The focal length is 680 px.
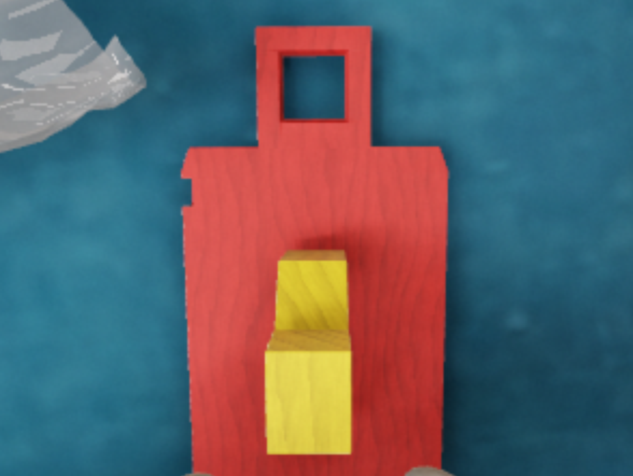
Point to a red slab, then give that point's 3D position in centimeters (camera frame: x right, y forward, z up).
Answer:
[336, 367], at (0.4, 12.3, -2.4)

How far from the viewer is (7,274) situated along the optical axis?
19.3 centimetres

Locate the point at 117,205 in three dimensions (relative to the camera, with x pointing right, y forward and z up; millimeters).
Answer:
(-55, 191, 8)

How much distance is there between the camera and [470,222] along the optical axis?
18.9cm

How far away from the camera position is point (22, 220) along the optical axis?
192 mm

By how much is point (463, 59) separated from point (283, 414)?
0.366 feet

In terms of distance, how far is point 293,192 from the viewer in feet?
0.606

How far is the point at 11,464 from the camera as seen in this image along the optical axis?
0.645 feet

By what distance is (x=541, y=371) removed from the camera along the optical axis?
0.191 m

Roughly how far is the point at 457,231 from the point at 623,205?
4.6 centimetres

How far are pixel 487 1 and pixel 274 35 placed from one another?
0.057 meters

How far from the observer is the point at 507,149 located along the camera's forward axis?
0.615 ft

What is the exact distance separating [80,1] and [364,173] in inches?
3.44

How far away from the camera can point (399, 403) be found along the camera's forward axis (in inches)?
7.41

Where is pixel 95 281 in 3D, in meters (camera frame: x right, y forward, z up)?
(-0.062, 0.192, -0.013)
